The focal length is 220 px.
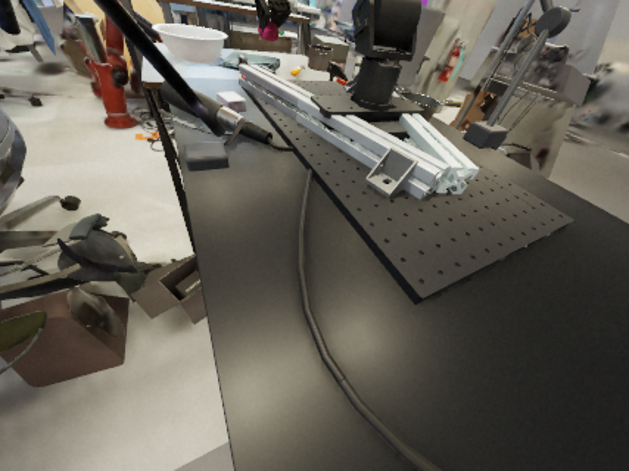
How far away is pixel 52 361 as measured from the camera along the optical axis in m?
0.61

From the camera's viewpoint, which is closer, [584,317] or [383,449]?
[383,449]

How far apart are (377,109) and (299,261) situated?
0.30 metres

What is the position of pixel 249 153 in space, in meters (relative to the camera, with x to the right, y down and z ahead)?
(-0.096, -0.122, 0.331)

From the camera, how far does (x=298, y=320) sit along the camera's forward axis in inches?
6.89

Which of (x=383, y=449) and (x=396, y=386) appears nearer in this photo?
(x=383, y=449)

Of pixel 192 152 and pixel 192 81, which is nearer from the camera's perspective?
pixel 192 152

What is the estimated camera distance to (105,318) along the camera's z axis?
642mm

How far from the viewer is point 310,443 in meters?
0.13

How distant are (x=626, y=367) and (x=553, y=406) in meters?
0.10

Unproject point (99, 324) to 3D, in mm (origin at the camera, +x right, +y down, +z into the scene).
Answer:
(-597, 247, 620)

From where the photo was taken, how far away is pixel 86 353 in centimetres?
63.3

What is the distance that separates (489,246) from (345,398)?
0.22m

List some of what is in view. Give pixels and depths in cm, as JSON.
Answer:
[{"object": "white bowl", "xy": [183, 46], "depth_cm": 65.0}]

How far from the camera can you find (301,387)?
0.15 metres

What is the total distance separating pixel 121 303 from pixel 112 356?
7.27 inches

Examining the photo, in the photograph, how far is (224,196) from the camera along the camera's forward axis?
0.26m

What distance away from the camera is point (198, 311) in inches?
31.52
